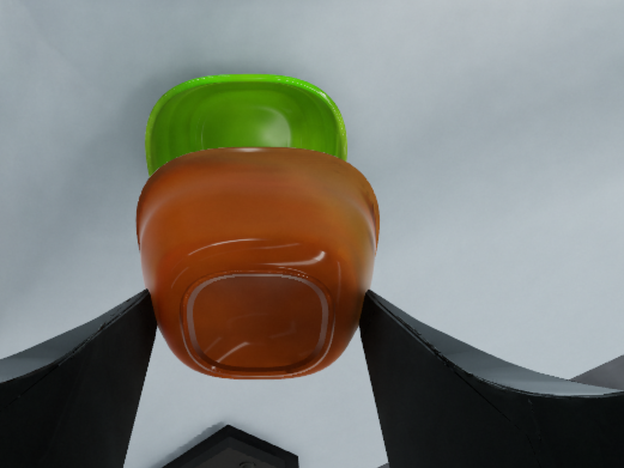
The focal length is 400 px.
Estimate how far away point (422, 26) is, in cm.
19.4
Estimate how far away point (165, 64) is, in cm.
20.3
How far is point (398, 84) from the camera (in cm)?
21.0
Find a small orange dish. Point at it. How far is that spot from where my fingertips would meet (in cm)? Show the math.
Where the fingertips would meet: at (257, 285), depth ≈ 14.5 cm
Small orange dish: at (258, 285), depth ≈ 12.6 cm
Ahead = object depth - fingertip depth = 12.6 - 14.5 = -1.9 cm
Right of the fingertips ≈ 0.1 cm
Down from the fingertips ≈ -0.1 cm
Straight-line distance = sqrt(ahead^2 + right^2 + down^2) = sqrt((-1.9)^2 + 0.1^2 + (-0.1)^2) = 1.9 cm
